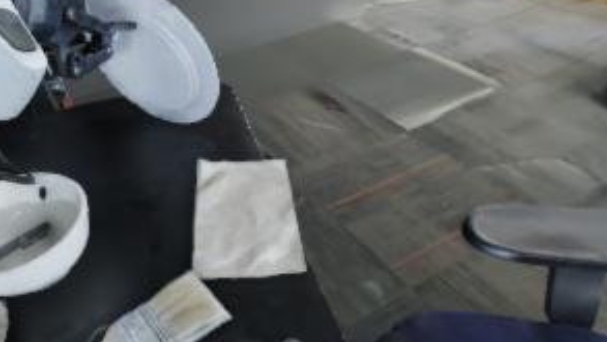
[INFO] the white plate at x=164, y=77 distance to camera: 47 centimeters
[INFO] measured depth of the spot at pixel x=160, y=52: 44 centimeters
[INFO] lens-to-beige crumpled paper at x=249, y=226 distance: 39 centimeters
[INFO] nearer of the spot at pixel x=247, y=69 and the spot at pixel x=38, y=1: the spot at pixel x=38, y=1
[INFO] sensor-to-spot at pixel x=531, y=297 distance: 124 centimeters
